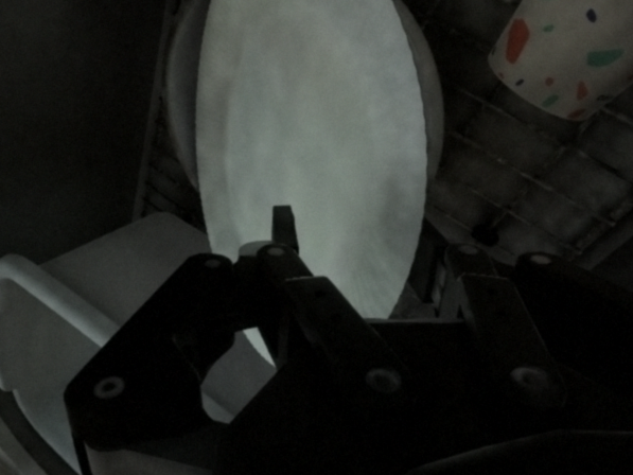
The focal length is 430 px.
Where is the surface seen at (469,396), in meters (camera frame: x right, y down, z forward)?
(0.027, 0.029, 0.083)

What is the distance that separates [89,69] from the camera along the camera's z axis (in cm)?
32.4

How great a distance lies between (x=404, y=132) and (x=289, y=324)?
79 mm

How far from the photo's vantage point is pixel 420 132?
0.460 ft

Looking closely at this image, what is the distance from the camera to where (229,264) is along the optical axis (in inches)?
4.57

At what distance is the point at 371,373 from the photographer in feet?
0.252

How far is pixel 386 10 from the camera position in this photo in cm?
14.1

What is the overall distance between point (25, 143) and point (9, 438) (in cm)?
37.5

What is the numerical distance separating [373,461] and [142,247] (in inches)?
14.52

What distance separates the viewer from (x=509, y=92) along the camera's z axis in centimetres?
30.0

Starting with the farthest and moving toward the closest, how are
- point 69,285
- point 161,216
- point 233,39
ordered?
point 161,216 > point 69,285 > point 233,39

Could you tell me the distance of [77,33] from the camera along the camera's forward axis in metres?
0.296

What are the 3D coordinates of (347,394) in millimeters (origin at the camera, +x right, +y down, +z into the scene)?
(5, 27, 76)

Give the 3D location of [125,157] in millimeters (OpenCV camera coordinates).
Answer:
(-202, -84, 428)

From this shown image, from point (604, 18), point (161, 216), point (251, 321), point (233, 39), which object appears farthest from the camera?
point (161, 216)

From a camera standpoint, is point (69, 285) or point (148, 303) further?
point (69, 285)

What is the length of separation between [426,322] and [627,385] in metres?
0.055

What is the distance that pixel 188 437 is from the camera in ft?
0.249

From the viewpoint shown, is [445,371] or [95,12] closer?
[445,371]

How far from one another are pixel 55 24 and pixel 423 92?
0.254 m

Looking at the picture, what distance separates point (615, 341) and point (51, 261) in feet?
1.254

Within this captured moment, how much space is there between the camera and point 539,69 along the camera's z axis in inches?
8.31

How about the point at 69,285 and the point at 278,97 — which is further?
the point at 69,285
